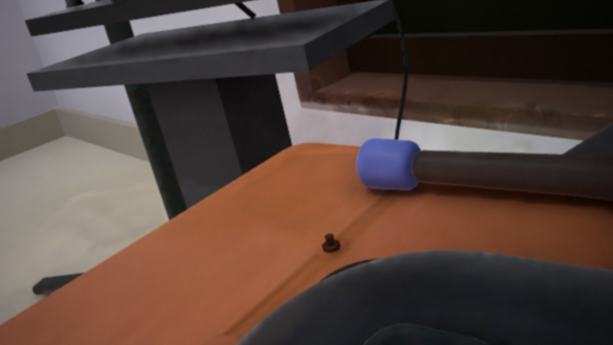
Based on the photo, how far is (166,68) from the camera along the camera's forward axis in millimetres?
293

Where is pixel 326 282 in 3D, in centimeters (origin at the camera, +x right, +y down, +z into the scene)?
(0.3, 1.5, 7.6)

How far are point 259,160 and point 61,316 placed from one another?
9.06 inches

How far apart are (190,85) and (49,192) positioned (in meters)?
1.41

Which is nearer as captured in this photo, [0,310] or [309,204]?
[309,204]

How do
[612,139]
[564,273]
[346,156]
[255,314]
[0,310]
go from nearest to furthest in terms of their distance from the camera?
[564,273] < [255,314] < [346,156] < [612,139] < [0,310]

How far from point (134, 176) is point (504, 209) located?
1511 millimetres

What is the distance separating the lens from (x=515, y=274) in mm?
65

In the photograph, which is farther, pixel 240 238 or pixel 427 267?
pixel 240 238

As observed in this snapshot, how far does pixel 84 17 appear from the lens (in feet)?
1.03

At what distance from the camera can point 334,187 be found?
0.497ft

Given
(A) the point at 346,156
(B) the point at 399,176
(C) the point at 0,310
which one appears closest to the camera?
(B) the point at 399,176

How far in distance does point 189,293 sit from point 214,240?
0.071 feet

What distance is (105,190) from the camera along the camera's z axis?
148.7 cm

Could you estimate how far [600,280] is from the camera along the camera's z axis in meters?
0.06

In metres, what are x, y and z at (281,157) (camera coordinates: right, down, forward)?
(-0.008, -0.005, 0.181)

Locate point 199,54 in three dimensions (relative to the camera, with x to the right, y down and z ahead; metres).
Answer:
(-0.054, -0.059, 0.280)

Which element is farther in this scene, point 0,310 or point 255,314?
point 0,310

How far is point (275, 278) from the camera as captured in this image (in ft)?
0.39

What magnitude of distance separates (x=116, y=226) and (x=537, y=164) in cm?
124.4

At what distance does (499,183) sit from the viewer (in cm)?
12.4

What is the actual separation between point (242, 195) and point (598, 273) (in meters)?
0.11

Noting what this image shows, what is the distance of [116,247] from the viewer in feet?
3.82
